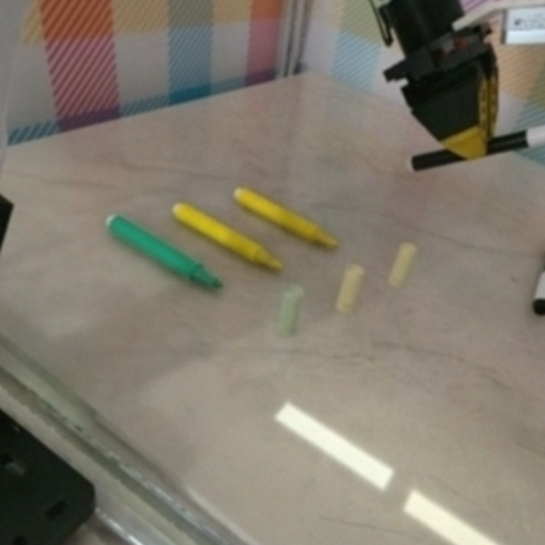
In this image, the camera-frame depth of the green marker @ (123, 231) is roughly 42.1 cm.
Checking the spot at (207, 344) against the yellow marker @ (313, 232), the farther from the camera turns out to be the yellow marker @ (313, 232).
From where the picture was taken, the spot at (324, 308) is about 39.1 cm away.
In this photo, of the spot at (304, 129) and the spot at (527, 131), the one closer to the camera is the spot at (527, 131).
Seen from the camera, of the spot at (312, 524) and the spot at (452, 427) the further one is the spot at (452, 427).
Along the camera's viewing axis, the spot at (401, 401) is 32.5 cm out.
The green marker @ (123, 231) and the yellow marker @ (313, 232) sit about 16.6 cm from each other.
